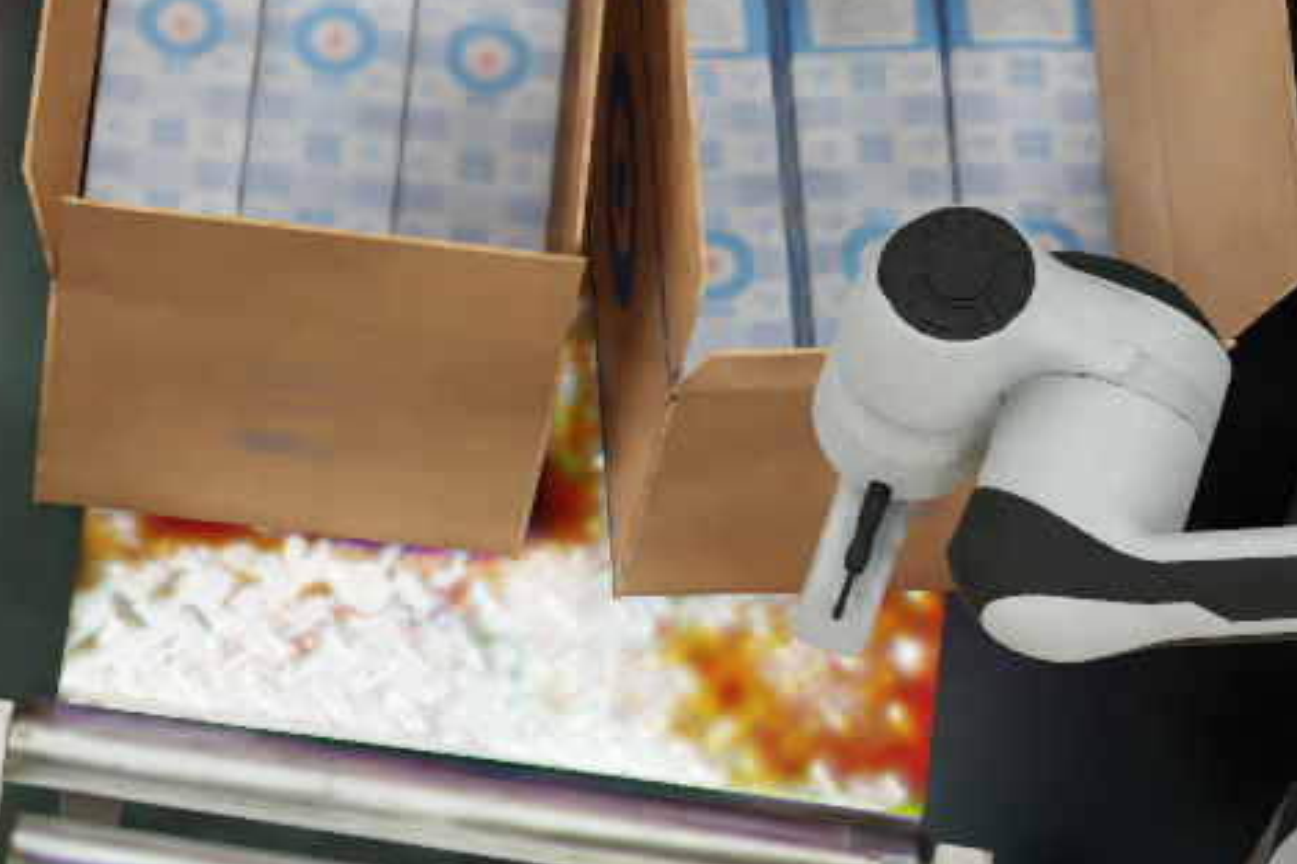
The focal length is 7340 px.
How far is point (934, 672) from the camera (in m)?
4.237
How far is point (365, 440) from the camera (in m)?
4.117
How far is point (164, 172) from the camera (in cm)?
416.4
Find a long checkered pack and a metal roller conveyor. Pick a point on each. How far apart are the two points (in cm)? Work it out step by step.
Long checkered pack: at (478, 81), depth ≈ 419.4 cm
Metal roller conveyor: at (718, 848), depth ≈ 422.4 cm
Gap in the image plane ≈ 46.2 cm
Depth gap = 422.4 - 419.4 = 3.0 cm
Straight-line distance = sqrt(gap in the image plane^2 + depth gap^2) = sqrt(46.2^2 + 3.0^2) = 46.3 cm
